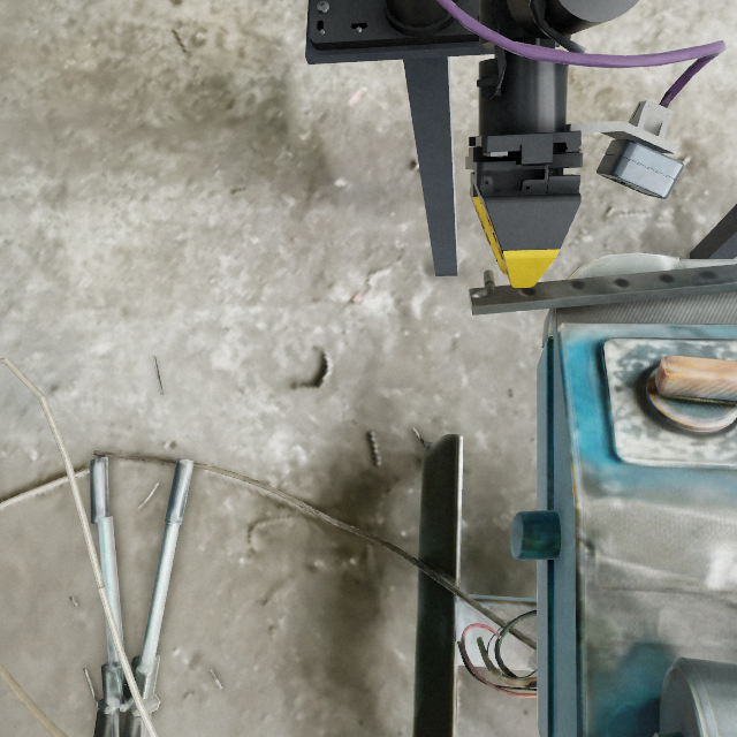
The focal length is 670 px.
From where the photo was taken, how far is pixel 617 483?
0.355m

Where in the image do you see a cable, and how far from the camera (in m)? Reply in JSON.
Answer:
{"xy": [234, 475], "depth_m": 1.266}

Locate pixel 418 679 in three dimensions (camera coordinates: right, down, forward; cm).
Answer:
(8.0, 50.1, 107.9)

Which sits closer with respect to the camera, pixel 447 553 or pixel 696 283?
pixel 696 283

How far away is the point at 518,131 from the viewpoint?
0.418 metres

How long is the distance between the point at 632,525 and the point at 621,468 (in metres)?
0.032

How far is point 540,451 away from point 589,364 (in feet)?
0.356

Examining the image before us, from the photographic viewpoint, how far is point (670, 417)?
0.370 m

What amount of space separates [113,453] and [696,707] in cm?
123.1

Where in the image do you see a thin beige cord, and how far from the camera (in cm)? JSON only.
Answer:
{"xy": [82, 519], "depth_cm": 56.5}

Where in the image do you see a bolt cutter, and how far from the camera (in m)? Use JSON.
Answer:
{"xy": [176, 501], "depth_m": 1.250}

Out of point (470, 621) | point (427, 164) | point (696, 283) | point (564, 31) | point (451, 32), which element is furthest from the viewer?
point (470, 621)

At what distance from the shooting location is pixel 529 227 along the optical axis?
0.418 m

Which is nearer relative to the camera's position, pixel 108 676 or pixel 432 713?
pixel 432 713

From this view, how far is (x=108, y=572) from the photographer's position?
124.9 centimetres

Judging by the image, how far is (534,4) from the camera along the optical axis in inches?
13.38

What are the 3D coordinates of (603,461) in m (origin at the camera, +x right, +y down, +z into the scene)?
(0.128, 0.050, 0.365)

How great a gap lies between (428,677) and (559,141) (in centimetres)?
90.3

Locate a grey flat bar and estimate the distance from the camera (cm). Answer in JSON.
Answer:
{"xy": [627, 287], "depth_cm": 45.9}

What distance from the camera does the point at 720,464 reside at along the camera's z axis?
35.7 cm

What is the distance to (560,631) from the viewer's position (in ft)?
1.302
